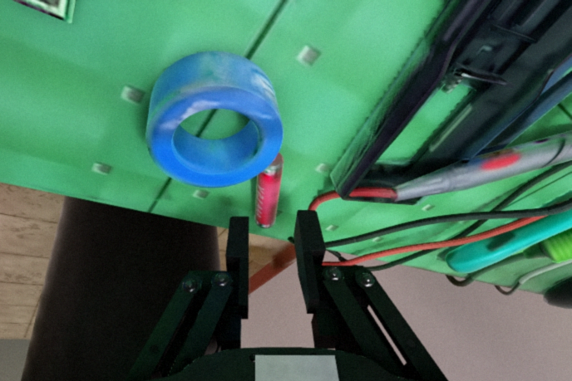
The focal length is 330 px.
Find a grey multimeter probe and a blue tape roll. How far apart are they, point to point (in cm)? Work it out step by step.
Grey multimeter probe: pixel (464, 181), depth ~ 12.7 cm
Blue tape roll: pixel (245, 157), depth ~ 10.8 cm
Offset across the image ~ 8.4 cm
Depth offset = 12.7 - 10.8 = 1.9 cm
Straight-line distance = sqrt(offset across the image**2 + depth offset**2) = sqrt(8.4**2 + 1.9**2) = 8.6 cm
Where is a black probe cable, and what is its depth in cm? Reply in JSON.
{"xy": [562, 208], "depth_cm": 11.8}
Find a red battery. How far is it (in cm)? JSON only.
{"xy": [265, 181], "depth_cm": 12.8}
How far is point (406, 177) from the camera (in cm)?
14.9
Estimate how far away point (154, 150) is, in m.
0.096
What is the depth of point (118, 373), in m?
0.169
